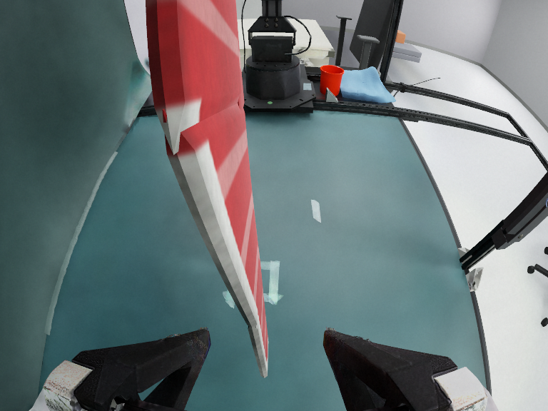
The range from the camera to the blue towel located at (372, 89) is 23.8 in.
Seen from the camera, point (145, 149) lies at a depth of 18.9 in.
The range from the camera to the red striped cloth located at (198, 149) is 1.3 in.
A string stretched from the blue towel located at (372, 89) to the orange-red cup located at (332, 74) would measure 5.5 in.
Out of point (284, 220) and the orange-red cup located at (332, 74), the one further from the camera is the orange-red cup located at (332, 74).
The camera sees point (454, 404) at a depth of 1.6 in.
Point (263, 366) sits 4.6 in from the camera.
